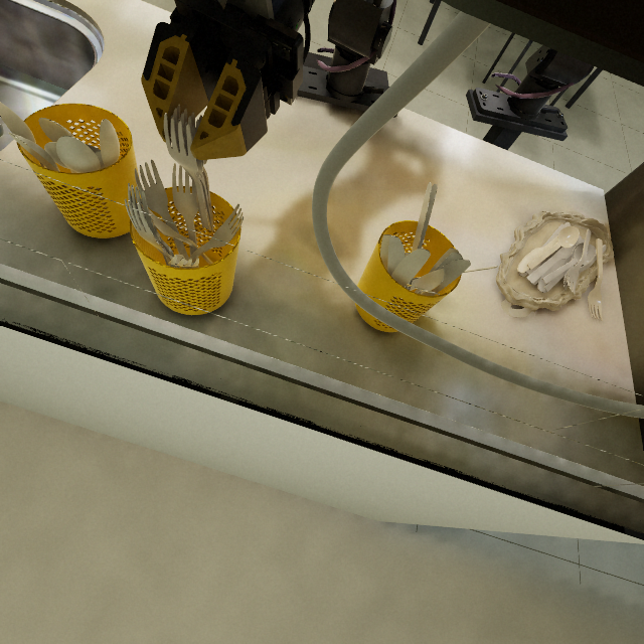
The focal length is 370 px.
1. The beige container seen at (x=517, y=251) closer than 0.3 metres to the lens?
No
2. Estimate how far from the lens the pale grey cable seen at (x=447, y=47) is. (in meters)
Roughly 0.108 metres from the viewpoint.
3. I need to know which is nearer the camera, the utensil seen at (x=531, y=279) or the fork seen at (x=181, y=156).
I'd say the fork.
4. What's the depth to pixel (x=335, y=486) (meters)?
Estimated at 0.735 metres.
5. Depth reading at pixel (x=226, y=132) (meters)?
Looks like 0.261 metres.
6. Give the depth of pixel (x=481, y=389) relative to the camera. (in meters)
About 0.457 metres from the camera.
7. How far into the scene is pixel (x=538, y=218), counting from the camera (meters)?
Depth: 0.610 metres.
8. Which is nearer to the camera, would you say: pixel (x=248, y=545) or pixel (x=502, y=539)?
Pixel (x=248, y=545) is nearer the lens.
